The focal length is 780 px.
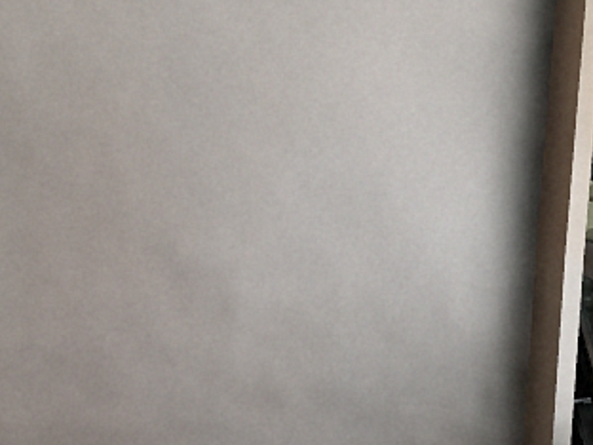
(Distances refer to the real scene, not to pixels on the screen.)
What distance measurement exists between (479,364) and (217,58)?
0.049 metres

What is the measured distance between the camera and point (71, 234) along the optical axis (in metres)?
0.091

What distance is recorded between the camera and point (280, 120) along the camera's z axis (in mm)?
93

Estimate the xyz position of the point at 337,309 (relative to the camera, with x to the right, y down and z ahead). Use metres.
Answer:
(0.005, 0.010, 0.098)

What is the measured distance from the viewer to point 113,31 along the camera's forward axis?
88 millimetres

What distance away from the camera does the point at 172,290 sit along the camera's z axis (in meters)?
0.094

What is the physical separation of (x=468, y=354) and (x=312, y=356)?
19mm

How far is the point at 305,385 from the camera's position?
0.098 metres

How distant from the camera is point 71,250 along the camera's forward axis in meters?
0.091

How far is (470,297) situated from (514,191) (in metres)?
0.014

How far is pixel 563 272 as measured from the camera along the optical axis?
93mm

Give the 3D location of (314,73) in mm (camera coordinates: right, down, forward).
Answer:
(2, -18, 93)

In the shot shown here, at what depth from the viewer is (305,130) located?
94 mm

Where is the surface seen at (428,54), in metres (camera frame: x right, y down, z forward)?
(0.015, -0.020, 0.095)

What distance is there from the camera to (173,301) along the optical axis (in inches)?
3.70

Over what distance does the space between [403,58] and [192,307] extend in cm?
3.9
